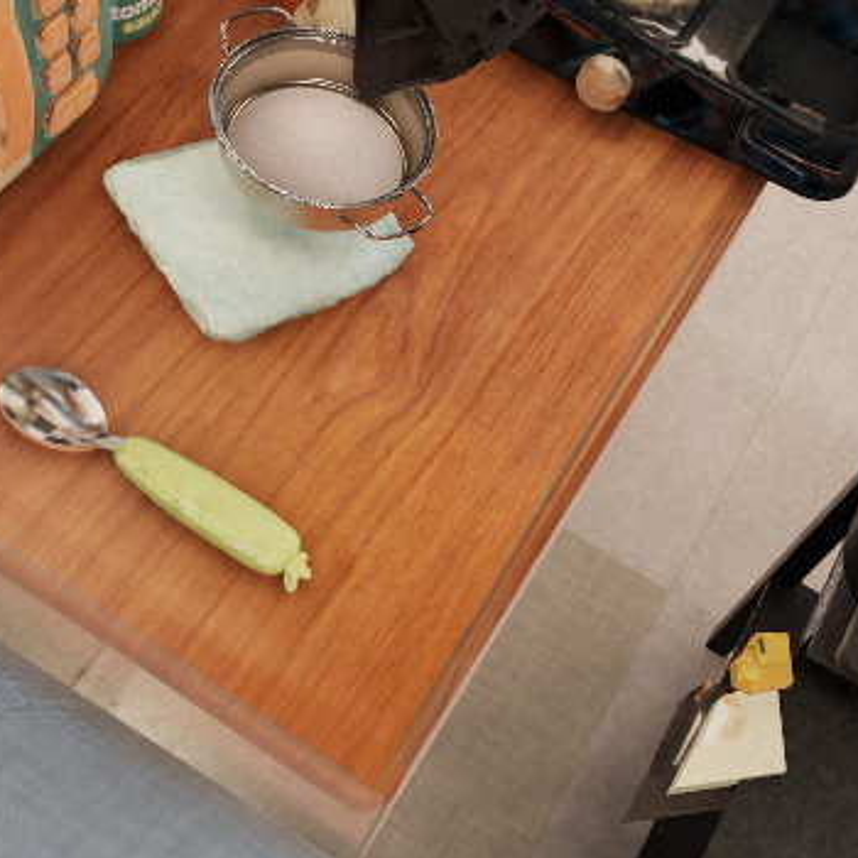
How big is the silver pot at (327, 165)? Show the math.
Real size ≈ 10.0 cm
Opposite edges: (208, 106), (438, 140)
Size in pixels = √((438 − 208)² + (140 − 106)²) = 232 px
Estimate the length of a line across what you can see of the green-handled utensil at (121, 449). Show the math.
Real size ≈ 14.8 cm
Opposite edges: (4, 380), (306, 558)
Size in pixels = √((306 − 4)² + (558 − 380)²) = 351 px
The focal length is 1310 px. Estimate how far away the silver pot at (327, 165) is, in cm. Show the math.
Distance from the camera = focal length × real size ÷ size in pixels = 1310 × 10.0 ÷ 232 = 56.5 cm
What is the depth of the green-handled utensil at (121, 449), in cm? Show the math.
Distance from the camera = focal length × real size ÷ size in pixels = 1310 × 14.8 ÷ 351 = 55.2 cm
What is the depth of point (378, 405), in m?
0.603
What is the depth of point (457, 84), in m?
0.714
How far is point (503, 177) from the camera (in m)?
0.690
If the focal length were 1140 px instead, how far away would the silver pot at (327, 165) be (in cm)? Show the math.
Distance from the camera = focal length × real size ÷ size in pixels = 1140 × 10.0 ÷ 232 = 49.1 cm
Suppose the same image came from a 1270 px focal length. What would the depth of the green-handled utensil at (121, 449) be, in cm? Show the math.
Distance from the camera = focal length × real size ÷ size in pixels = 1270 × 14.8 ÷ 351 = 53.5 cm
